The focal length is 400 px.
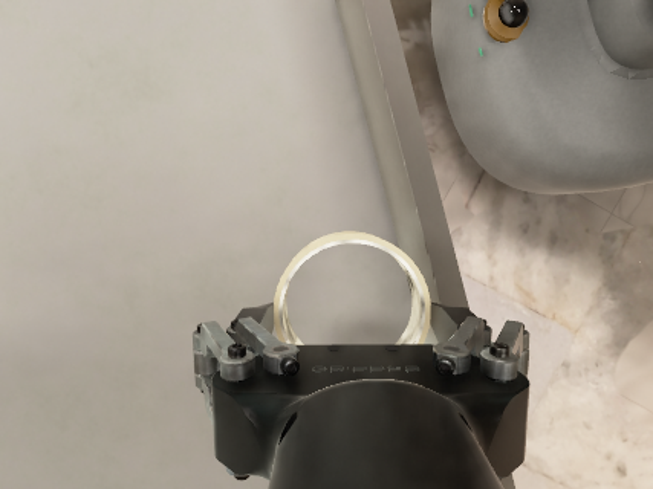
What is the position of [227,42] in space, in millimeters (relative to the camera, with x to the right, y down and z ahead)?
(-87, -178, 350)

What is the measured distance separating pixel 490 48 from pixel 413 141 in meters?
0.441

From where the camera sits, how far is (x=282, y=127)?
0.352m

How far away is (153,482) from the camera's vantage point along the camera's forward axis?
0.353 m

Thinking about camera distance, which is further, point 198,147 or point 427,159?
point 198,147

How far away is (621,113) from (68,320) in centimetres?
73.8

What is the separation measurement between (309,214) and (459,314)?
195mm

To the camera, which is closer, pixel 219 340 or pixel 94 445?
pixel 219 340

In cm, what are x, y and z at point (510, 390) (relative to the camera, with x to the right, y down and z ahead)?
(5.0, 4.0, 11.0)

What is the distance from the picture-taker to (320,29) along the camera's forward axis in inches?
13.87

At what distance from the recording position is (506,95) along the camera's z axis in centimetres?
60.0

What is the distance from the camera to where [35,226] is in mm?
348

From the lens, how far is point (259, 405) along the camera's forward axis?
0.106 metres

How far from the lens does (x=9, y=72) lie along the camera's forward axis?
1.133ft

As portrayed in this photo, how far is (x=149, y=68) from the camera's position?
1.144 feet

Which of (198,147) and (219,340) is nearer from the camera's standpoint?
(219,340)

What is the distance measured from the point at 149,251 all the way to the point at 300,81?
200 mm
